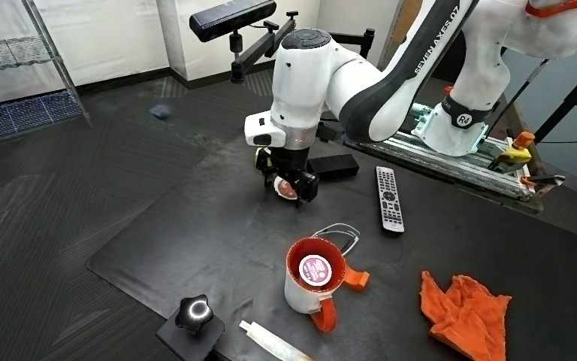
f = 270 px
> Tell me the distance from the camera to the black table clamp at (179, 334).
approx. 37.6 centimetres
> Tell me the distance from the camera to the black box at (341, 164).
approx. 69.1 centimetres
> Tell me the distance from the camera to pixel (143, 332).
approx. 112.5 centimetres
